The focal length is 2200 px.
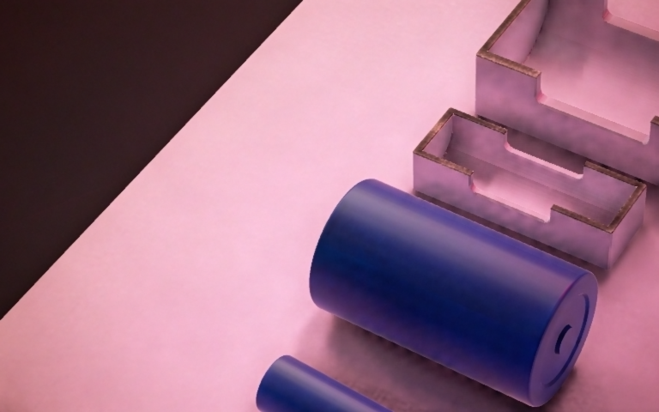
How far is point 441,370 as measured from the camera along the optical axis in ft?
1.672

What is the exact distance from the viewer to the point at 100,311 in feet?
1.725

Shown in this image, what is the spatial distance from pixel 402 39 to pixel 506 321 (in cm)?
13.0

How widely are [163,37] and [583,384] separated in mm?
167

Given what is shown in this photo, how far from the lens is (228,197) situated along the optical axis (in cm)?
55.0

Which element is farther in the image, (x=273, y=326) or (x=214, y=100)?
(x=214, y=100)

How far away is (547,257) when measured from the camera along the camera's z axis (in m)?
0.491

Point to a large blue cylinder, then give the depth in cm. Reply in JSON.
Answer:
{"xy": [428, 292], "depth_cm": 48.9}

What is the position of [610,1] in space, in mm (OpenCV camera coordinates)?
(76, -55, 597)

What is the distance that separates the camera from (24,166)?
57.0 cm

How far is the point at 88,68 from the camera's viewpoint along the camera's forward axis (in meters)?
0.595

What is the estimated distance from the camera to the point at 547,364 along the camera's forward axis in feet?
1.608

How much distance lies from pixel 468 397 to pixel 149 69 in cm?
14.5

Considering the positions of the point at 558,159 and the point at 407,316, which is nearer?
the point at 407,316

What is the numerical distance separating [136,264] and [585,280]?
114 mm

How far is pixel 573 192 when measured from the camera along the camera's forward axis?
542 millimetres

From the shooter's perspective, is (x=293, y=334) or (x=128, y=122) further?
(x=128, y=122)

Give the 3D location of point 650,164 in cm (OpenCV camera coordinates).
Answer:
(7.9, -1.0, 54.5)
